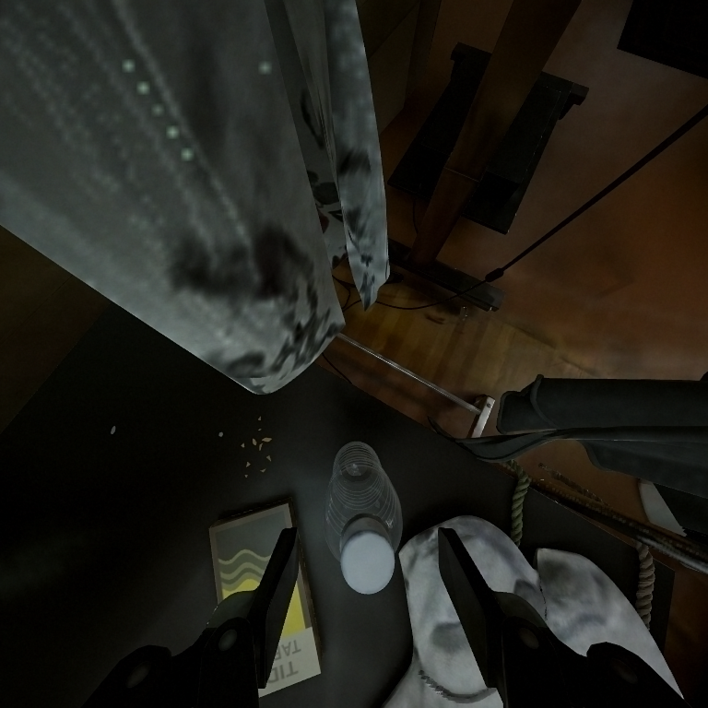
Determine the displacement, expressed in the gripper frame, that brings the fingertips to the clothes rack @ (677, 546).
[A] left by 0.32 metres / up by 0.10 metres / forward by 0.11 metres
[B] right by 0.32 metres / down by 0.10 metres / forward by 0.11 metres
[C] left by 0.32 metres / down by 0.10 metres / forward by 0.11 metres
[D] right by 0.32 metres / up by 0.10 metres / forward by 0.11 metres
[B] right by 0.32 metres / down by 0.10 metres / forward by 0.11 metres

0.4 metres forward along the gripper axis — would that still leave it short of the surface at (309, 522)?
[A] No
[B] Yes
[A] No

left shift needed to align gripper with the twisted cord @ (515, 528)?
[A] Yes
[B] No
[B] No

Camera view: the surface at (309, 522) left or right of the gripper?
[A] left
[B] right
[A] left

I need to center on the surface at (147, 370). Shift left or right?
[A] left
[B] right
[A] left

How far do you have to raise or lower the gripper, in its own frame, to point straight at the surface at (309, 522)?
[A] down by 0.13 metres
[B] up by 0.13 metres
[A] down by 0.13 metres

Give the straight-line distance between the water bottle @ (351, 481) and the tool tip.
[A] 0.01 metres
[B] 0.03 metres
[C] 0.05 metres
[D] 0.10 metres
[C] 0.05 metres

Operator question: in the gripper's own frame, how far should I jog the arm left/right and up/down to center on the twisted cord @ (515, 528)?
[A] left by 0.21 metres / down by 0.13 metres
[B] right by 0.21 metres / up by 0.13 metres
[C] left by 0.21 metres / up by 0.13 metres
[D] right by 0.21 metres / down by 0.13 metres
[D] right by 0.21 metres / down by 0.13 metres

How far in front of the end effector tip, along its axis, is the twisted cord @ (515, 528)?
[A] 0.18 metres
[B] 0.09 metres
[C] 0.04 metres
[A] 0.18 metres

